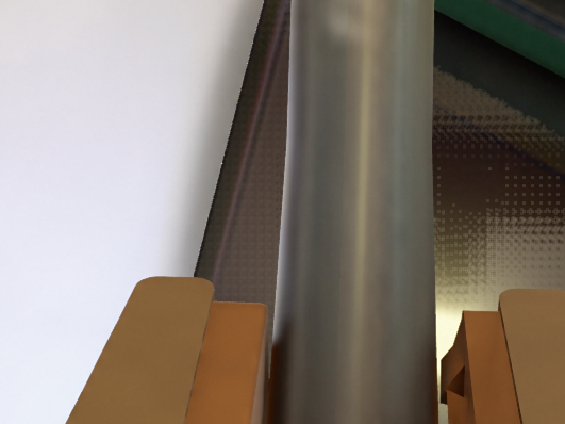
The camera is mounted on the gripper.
Query: Give me the depth of the surface at (162, 163). Answer in cm. Tell me briefly.
Result: 21.0cm.
Query: Along the viewing direction, how far away is the surface at (541, 111) (cm)? Tell me briefly.
Result: Around 21.5cm.
Query: From this vantage point, how far off is the surface at (463, 226) (cm)? Tell me briefly.
Result: Looks like 20.5cm.
Query: Tell me how far it is between the surface at (457, 316) and the surface at (429, 332). Answer in cm. Tell me briefly.
Result: Straight line: 13.4cm.
Query: The surface at (541, 111) and the surface at (275, 403): distance (cm)? Answer in a sentence.
Result: My estimate is 15.9cm.
Query: Farther one, the surface at (429, 332) or the surface at (237, 239)? Answer in a sentence.
Result: It's the surface at (237, 239).
Query: which of the surface at (457, 316) and the surface at (275, 403) does the camera see from farther away
Tell me briefly.
Result: The surface at (457, 316), I'd say.
Query: What is the direct line distance between the surface at (463, 226) and the surface at (162, 163) (cm)? Answer in a sentence.
Result: I get 5.3cm.
